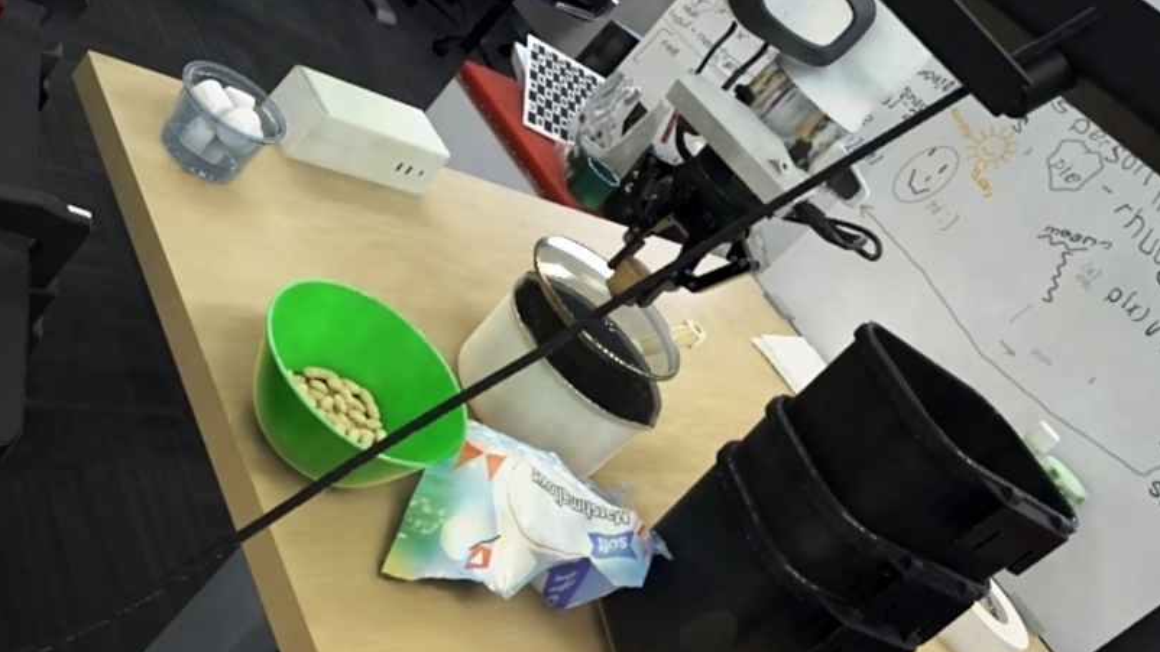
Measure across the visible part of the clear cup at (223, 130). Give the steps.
Actual size ≈ 8.0 cm
Opposite edges: (181, 88), (253, 160)
Apparent size = sqrt((253 - 181)^2 + (160 - 88)^2) = 102 px
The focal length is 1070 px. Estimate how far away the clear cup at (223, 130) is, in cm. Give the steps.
Depth = focal length * actual size / apparent size = 1070 * 8.0 / 102 = 83.9 cm
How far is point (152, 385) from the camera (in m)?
1.797
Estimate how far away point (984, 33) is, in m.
0.330
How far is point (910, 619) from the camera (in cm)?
68.8
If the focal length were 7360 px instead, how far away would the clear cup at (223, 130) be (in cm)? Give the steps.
Depth = focal length * actual size / apparent size = 7360 * 8.0 / 102 = 577.3 cm
